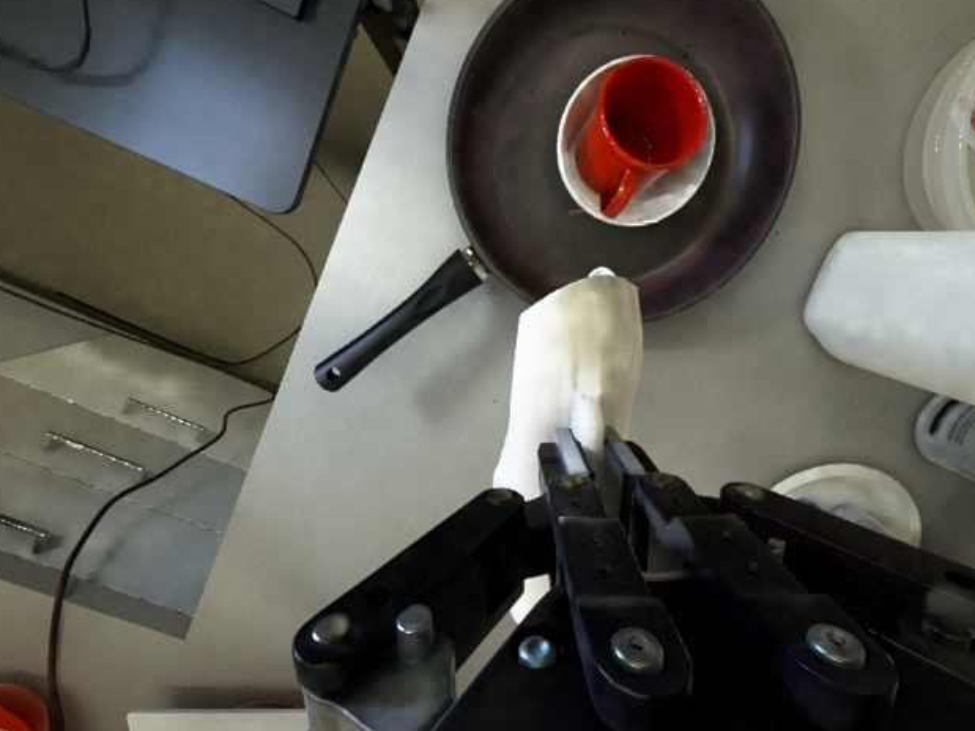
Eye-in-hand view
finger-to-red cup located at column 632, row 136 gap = 39.7 cm
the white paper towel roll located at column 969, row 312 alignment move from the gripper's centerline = right: 31.5 cm / up: 2.0 cm
